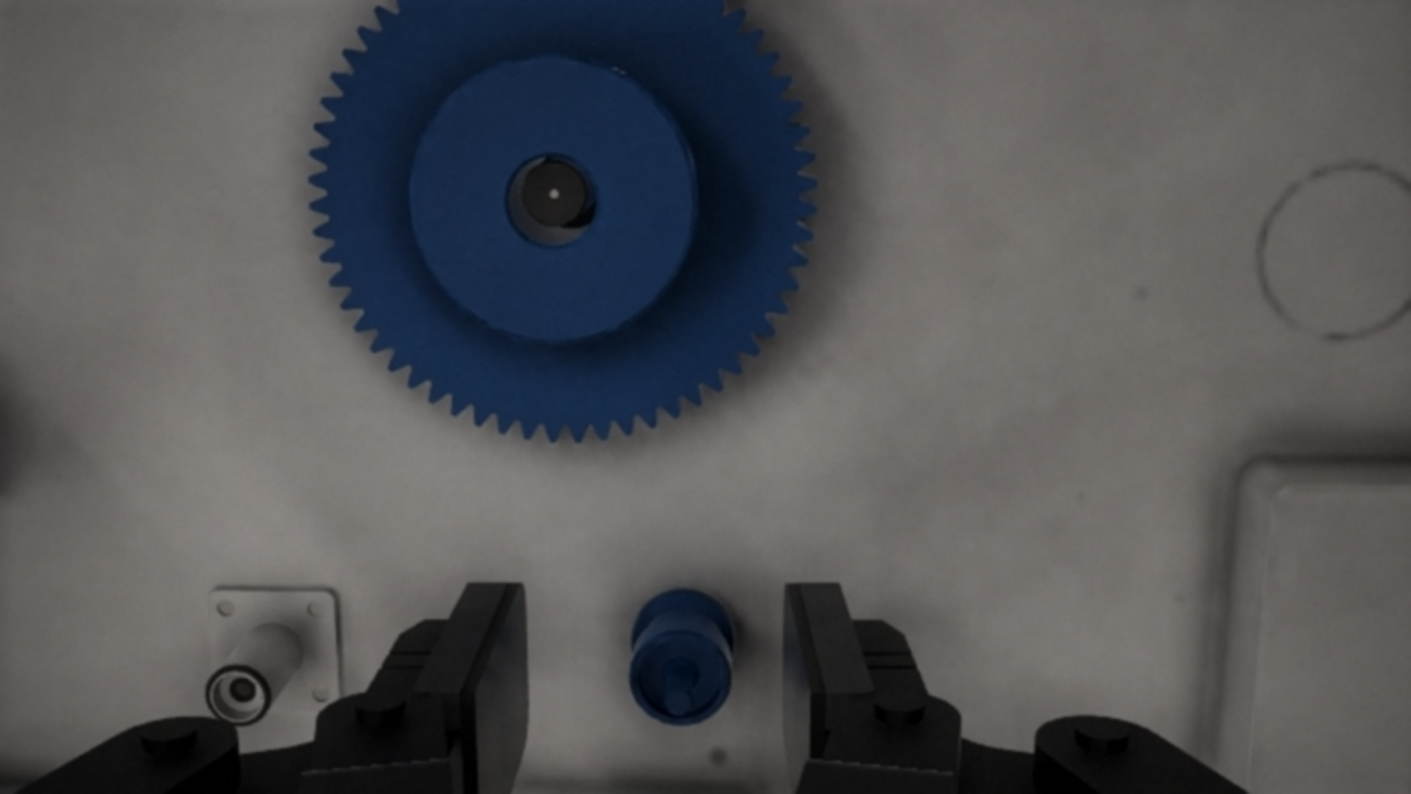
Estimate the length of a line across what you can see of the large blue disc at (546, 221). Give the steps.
Physical size ≈ 5.8 cm
Opposite edges: (327, 221), (800, 221)
Apparent size = 800 - 327 = 473 px
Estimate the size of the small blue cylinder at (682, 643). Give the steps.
Physical size ≈ 1.9 cm
Opposite edges: (678, 725), (685, 588)
Apparent size = sqrt((685 - 678)^2 + (725 - 588)^2) = 137 px
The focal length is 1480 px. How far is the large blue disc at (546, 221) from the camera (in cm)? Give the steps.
Depth = focal length * physical size / apparent size = 1480 * 5.8 / 473 = 18.1 cm
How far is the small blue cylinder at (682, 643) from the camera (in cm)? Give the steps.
Depth = focal length * physical size / apparent size = 1480 * 1.9 / 137 = 20.5 cm
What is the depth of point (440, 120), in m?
0.169
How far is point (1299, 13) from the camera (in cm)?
18.5
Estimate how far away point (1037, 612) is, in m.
0.202
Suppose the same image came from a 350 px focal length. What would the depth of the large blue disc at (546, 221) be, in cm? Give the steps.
Depth = focal length * physical size / apparent size = 350 * 5.8 / 473 = 4.3 cm
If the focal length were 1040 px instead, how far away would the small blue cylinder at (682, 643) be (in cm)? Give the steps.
Depth = focal length * physical size / apparent size = 1040 * 1.9 / 137 = 14.4 cm
